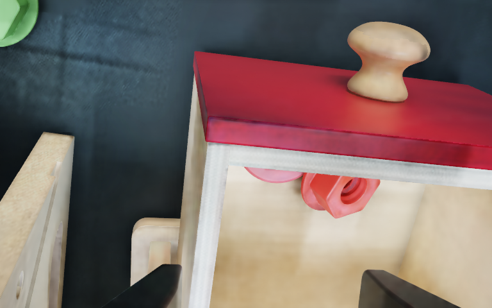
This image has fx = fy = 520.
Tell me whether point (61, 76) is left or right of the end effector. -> left
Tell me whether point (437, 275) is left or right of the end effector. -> right
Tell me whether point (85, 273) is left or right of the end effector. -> left
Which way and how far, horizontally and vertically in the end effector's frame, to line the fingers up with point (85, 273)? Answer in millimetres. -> 73 millimetres to the left; 60 millimetres down
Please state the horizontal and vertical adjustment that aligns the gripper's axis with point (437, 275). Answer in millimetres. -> 80 millimetres to the right; 48 millimetres down
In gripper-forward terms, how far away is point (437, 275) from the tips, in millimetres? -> roughly 94 millimetres
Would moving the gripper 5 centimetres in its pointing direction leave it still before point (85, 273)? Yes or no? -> yes
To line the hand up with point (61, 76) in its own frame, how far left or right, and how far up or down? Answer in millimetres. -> 72 millimetres to the left; 33 millimetres up
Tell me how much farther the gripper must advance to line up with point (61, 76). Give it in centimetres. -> roughly 11.4 centimetres
